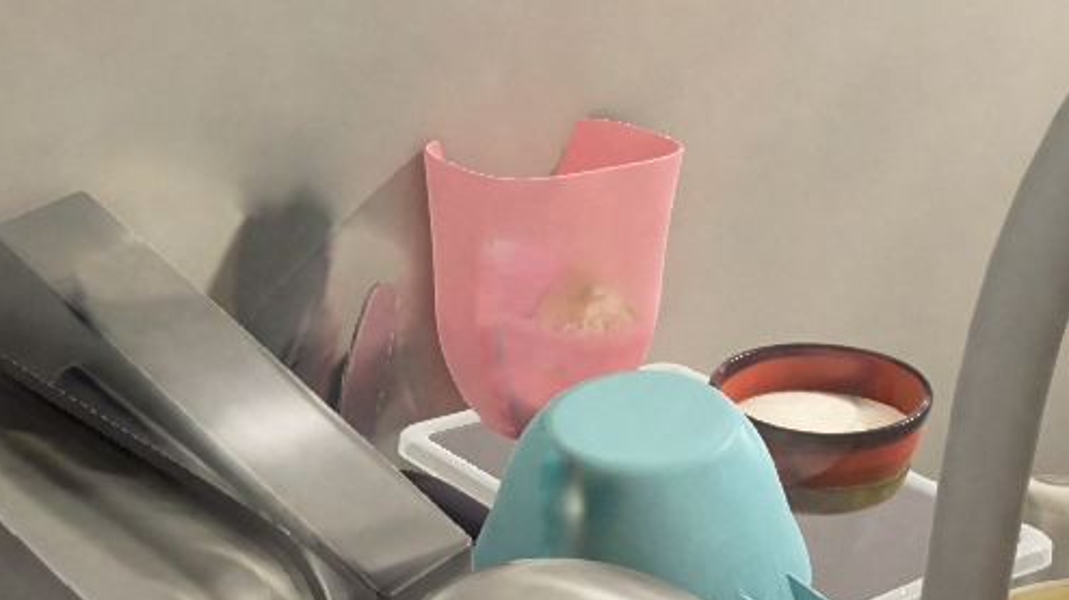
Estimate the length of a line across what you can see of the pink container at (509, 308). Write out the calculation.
True size ≈ 12.7 cm
Edges: (435, 287), (661, 271)
Size in the image = √((661 - 435)² + (287 - 271)²) = 227 px
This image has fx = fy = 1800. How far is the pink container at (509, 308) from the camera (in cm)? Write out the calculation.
Distance from the camera = focal length · true size / size in the image = 1800 · 12.7 / 227 = 100.7 cm
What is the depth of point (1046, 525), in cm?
114.9
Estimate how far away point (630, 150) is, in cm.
103.0
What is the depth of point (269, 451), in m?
0.746
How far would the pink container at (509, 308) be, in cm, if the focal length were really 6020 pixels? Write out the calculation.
Distance from the camera = focal length · true size / size in the image = 6020 · 12.7 / 227 = 336.8 cm
